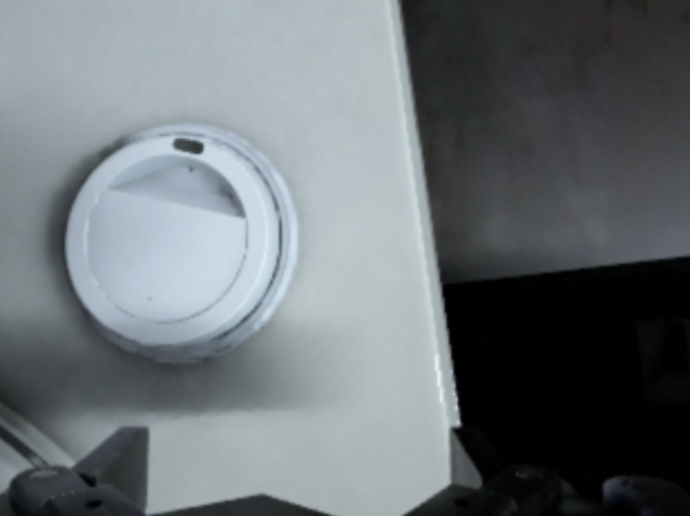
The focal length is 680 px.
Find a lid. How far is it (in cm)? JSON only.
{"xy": [226, 266], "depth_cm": 24.4}
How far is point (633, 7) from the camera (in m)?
1.14
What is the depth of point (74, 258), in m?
0.25
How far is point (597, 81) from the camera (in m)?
1.13
